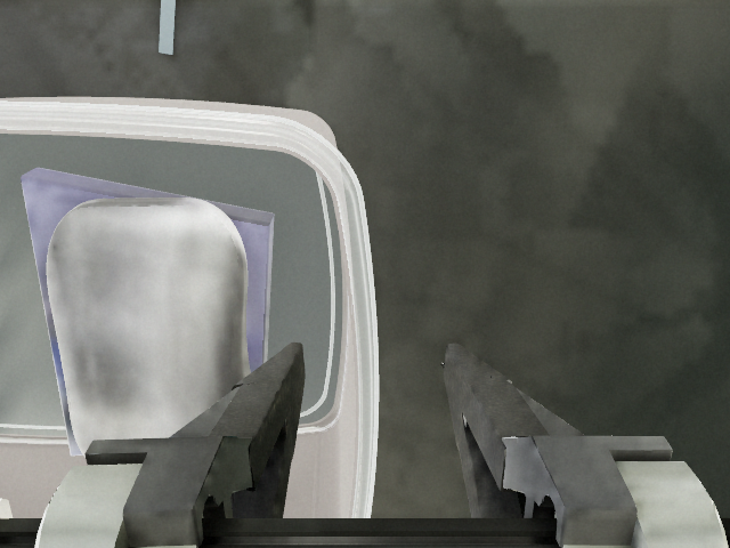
Question: Give the depth of the spot at (708,332) relative to the camera. I need it in meters. Digits only.
Answer: 0.259

Question: Please tell me the depth of the spot at (128,391) as seen from the camera. I need it in meters. Digits only.
Answer: 0.203

Question: Depth ordering question: the spot at (381,441) in front of the spot at (613,464) relative to the camera? True or false?
Answer: False

